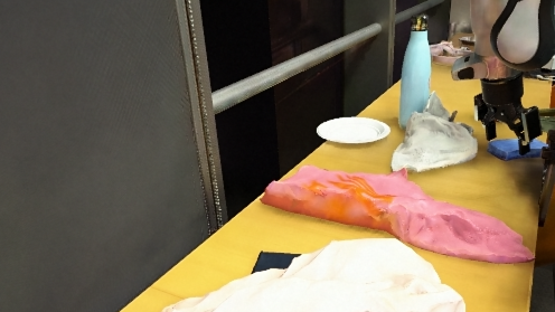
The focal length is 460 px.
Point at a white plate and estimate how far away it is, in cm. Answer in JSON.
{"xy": [364, 130], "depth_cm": 111.9}
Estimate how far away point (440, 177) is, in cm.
87.9
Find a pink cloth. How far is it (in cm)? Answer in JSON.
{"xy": [414, 218], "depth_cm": 67.6}
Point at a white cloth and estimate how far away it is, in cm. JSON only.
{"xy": [417, 152], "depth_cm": 93.7}
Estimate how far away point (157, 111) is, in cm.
64.5
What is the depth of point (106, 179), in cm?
58.6
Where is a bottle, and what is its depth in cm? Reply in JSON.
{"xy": [414, 101], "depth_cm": 106.4}
